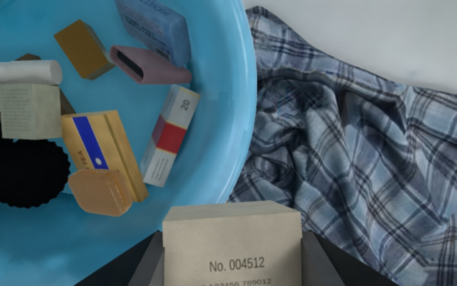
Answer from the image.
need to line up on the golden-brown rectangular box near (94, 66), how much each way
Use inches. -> 5.0 inches left, 3.6 inches up
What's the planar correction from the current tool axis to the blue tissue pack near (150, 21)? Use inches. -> 2.6 inches left, 4.9 inches up
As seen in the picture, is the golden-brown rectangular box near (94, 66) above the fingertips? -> yes
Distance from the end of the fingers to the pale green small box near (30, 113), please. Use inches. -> 8.7 inches
